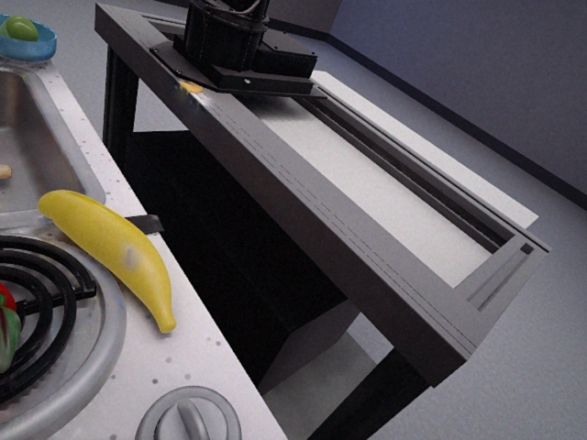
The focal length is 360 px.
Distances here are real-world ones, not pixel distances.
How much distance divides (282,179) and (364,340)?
0.797 meters

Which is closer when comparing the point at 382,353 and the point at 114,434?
the point at 114,434

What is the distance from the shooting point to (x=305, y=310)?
0.466 meters

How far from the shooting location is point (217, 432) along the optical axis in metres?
0.184

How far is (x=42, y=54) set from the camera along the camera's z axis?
1.355 feet

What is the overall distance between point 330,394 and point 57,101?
59.2 centimetres

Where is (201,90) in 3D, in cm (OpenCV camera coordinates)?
(-11.5, -16.1, 44.5)

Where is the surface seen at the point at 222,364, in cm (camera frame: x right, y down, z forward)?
(-4.5, 9.0, 22.4)

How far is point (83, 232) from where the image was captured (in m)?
0.231

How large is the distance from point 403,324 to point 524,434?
100.5 centimetres

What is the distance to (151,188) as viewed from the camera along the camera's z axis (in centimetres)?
61.3

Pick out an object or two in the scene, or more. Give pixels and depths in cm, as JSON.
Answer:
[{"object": "yellow banana", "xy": [152, 289], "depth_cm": 22.4}]

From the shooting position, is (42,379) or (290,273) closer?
(42,379)

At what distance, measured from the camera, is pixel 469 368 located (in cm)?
108.5

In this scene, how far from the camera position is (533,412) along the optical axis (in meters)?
1.044

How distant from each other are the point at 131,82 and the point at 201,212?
0.293 metres

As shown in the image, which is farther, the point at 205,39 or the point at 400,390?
the point at 205,39

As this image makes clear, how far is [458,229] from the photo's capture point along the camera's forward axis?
50.9 cm
